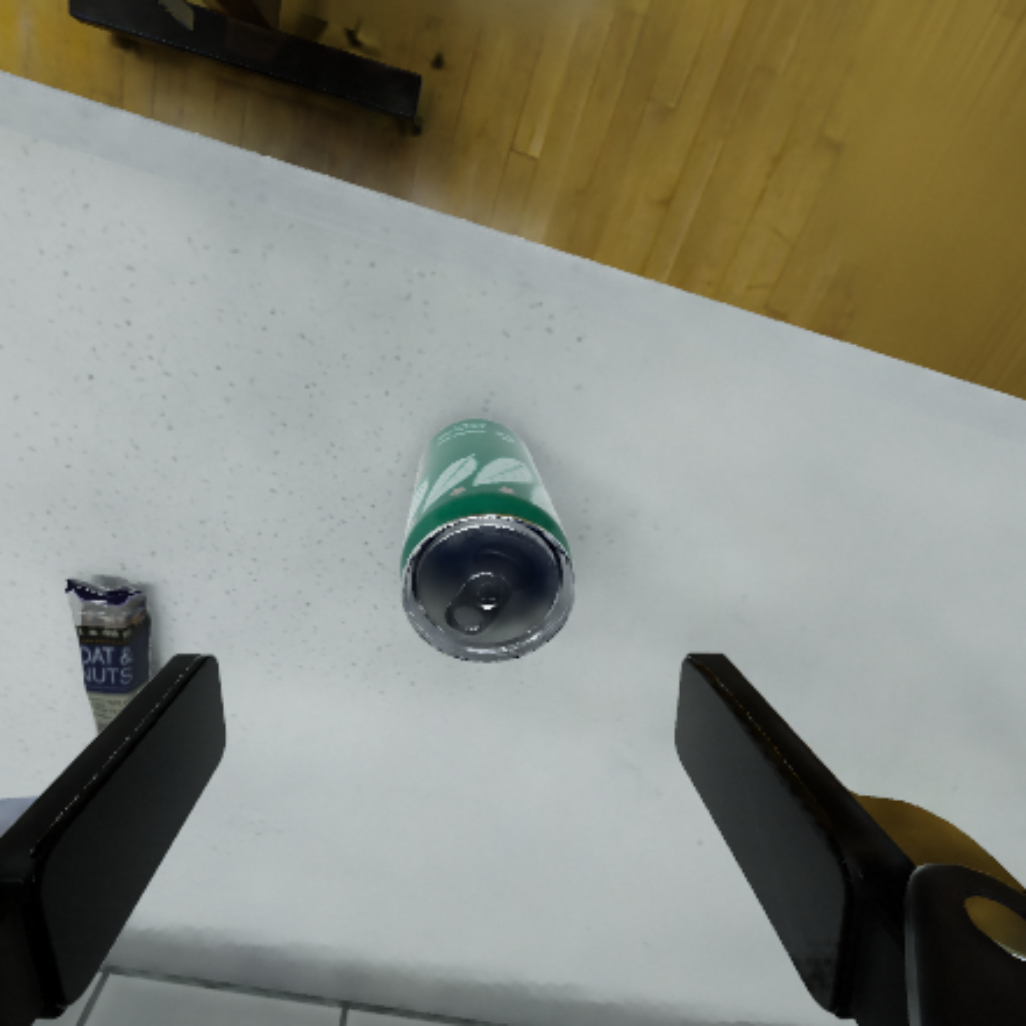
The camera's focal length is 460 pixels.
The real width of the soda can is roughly two inches.
